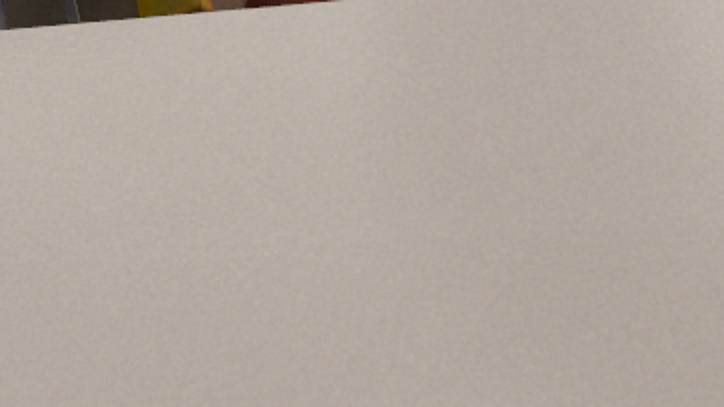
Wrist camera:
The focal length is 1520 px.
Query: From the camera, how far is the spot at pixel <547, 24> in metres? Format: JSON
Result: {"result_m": 0.481}
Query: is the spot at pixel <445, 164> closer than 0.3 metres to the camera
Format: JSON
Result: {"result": false}
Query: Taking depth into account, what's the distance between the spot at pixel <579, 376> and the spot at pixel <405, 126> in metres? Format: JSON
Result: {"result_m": 0.126}
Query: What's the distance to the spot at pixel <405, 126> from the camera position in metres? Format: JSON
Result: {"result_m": 0.433}
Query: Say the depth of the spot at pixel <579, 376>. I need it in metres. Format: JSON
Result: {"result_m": 0.327}
